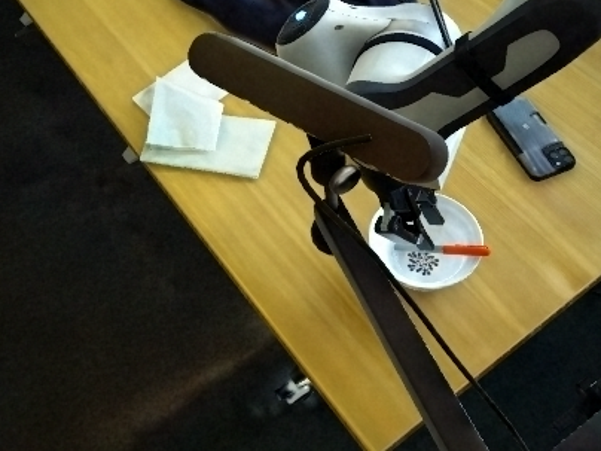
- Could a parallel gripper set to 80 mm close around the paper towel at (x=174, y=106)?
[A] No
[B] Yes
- A
